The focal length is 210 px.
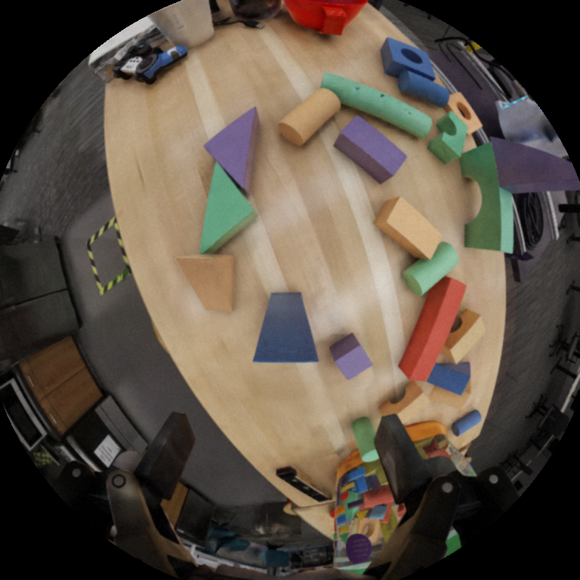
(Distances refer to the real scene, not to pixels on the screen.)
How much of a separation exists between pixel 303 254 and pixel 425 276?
149 millimetres

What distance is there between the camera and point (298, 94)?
7.84 inches

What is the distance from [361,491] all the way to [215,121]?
2.031ft

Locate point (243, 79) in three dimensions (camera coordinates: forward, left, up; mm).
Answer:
(190, 65, 296)

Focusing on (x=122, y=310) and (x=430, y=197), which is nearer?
(x=430, y=197)

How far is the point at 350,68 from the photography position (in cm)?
18.4

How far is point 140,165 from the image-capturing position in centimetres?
21.6

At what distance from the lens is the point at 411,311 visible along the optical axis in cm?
26.4

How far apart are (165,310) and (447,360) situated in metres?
0.456

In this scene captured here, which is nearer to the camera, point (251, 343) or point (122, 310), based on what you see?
point (251, 343)

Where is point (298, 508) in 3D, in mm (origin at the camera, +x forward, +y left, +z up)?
(410, -27, -676)

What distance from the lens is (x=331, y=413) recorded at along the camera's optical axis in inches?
11.86

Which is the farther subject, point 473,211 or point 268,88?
point 473,211

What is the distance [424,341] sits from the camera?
23.9 centimetres

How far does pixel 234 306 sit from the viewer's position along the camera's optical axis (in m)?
0.261

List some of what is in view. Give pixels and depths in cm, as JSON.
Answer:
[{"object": "red rectangular block", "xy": [422, 365], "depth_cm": 24.3}, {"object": "long green cylinder block", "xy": [393, 115], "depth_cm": 18.1}, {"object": "small green arch block", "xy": [455, 137], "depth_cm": 17.4}, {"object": "long black bar", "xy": [293, 476], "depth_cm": 32.3}, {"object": "purple block", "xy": [353, 353], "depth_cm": 23.5}, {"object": "tall blue triangle block", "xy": [287, 337], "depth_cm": 13.9}]

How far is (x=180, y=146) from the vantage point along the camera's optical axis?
213 millimetres

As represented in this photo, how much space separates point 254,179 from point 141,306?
5.095 ft
